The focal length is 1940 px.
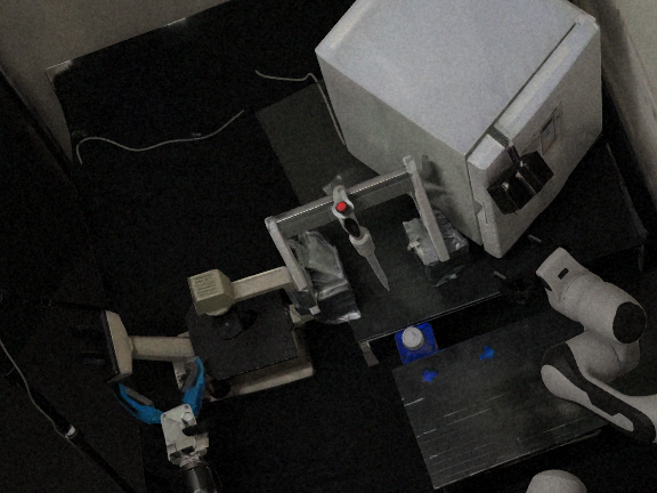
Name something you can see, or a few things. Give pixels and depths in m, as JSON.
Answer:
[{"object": "black block", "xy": [511, 199], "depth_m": 3.337}, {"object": "pipette", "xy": [353, 226], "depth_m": 3.437}, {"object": "white capped bottle", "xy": [428, 334], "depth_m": 3.721}]

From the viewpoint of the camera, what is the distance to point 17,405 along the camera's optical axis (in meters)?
4.760

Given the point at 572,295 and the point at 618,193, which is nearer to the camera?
the point at 572,295

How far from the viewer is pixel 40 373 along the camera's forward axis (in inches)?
188.20

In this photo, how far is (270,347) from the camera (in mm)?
3729

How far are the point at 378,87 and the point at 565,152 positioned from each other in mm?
435

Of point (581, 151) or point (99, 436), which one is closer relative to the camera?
point (581, 151)

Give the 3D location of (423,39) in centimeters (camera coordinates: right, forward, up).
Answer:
(16.7, 341.0, 36.3)

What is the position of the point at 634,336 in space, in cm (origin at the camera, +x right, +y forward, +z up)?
(51.5, 328.2, -15.1)

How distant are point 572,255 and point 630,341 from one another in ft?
0.821

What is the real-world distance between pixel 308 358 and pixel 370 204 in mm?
519

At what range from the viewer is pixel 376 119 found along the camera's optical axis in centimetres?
349.2

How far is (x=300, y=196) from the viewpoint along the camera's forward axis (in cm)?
385.9

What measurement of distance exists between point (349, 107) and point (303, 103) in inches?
15.39

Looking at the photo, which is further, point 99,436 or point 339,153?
point 99,436

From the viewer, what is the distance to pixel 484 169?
3.314 metres

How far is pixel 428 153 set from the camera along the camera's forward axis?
3447 mm

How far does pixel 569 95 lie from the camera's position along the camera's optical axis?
3.447m
